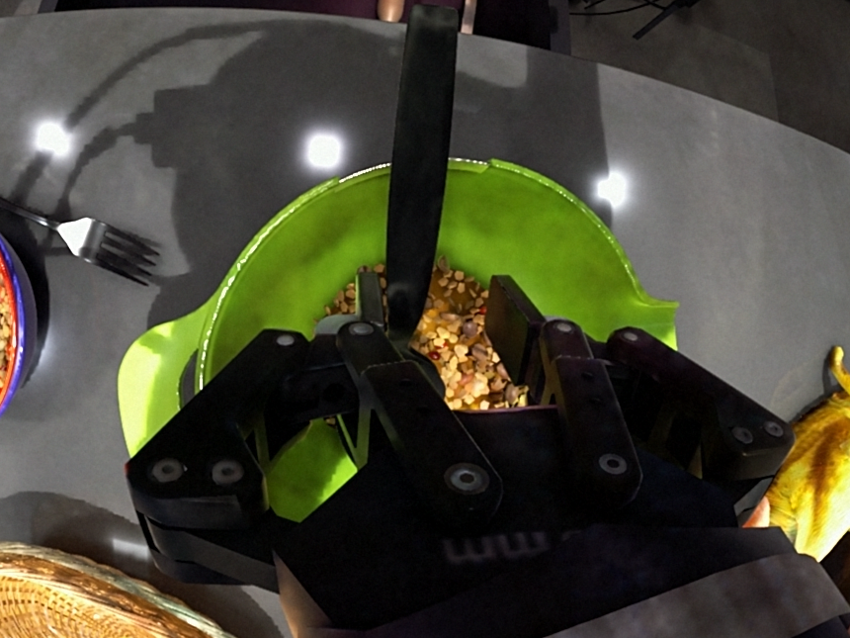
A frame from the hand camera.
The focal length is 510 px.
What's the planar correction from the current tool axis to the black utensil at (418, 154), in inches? The gripper should go 0.1 in left and 1.7 in up.
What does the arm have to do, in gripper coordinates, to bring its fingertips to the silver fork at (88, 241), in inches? In the end effector's own frame, reaching the silver fork at (88, 241) takes a move of 7.1 in left, 0.5 in down and 4.1 in forward.
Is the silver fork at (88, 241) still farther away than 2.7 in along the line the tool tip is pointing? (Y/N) Y
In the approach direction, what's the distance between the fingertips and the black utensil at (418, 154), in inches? Approximately 1.2 in.
